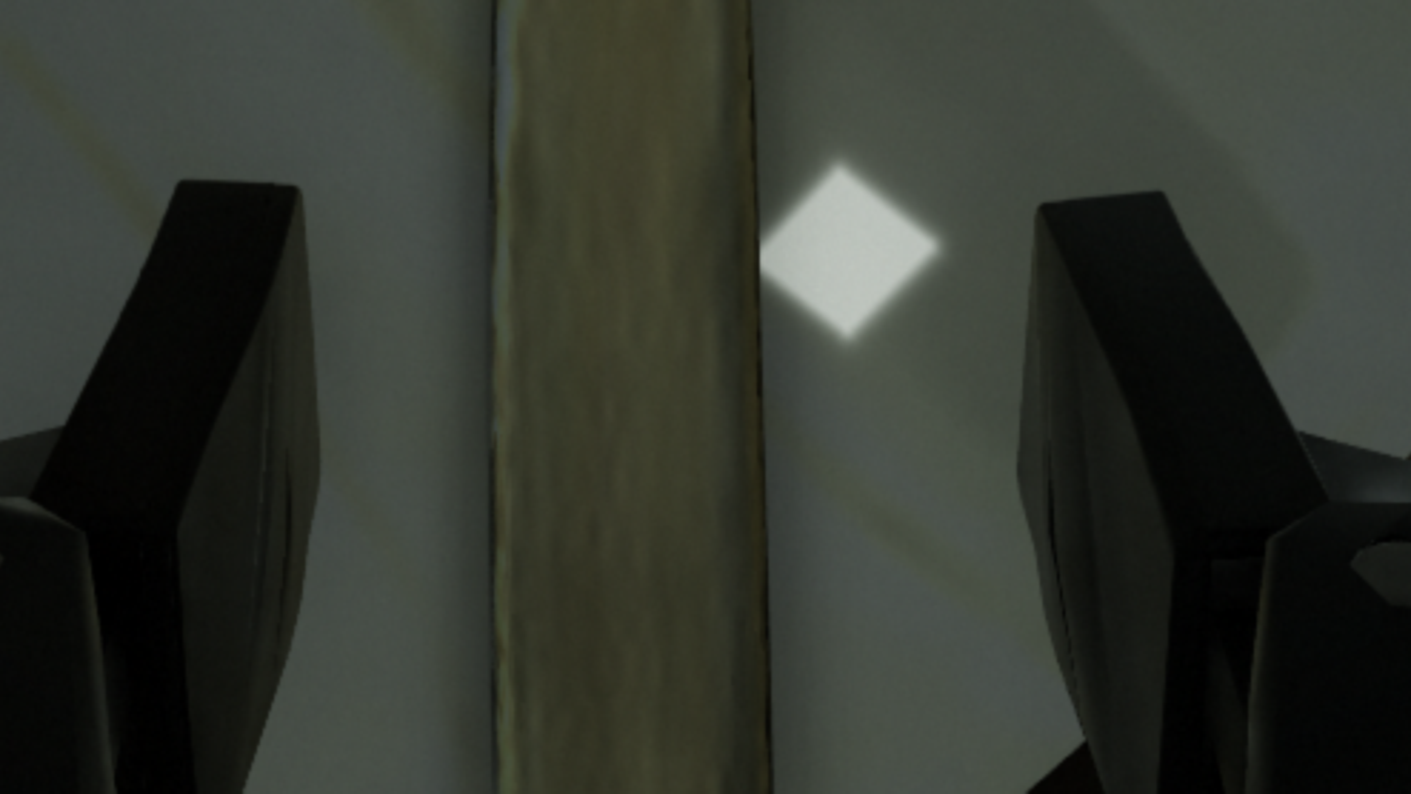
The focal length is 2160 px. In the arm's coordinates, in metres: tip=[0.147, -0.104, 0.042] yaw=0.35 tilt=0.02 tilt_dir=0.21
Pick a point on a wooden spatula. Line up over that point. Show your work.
Wooden spatula: pixel (658, 612)
Spot straight below the gripper: (658, 26)
Error right in the image ≈ 0.000 m
Error up in the image ≈ -0.059 m
Image right, in the arm's axes = (cos(yaw), sin(yaw)) = (cos(0.35), sin(0.35)) = (0.939, 0.343)
Image up, in the arm's axes = (-sin(yaw), cos(yaw)) = (-0.343, 0.939)
Move = error right × image right + error up × image up = 0.000 × (0.939, 0.343) + (-0.059) × (-0.343, 0.939) = (0.020, -0.055) m
Target = tip + move = (0.147, -0.104) + (0.020, -0.055) = (0.167, -0.159) m
Distance to move = √(0.020² + (-0.055)²) = 0.059 m
Lined up before moving (within 0.02 m)? 0.059 ≥ 0.02, so no
